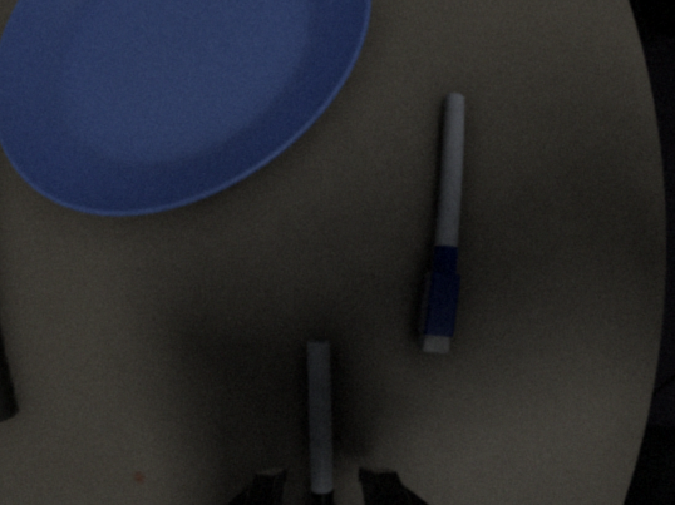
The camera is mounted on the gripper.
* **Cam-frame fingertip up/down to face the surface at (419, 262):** Up
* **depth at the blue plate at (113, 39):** 6.9 in
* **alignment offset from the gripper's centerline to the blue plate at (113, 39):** Left by 4.1 in / up by 7.6 in
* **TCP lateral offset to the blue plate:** Left by 4.1 in
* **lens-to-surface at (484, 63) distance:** 6.5 in
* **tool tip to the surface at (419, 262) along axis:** 0.5 in
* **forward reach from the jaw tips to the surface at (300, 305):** 0.6 in
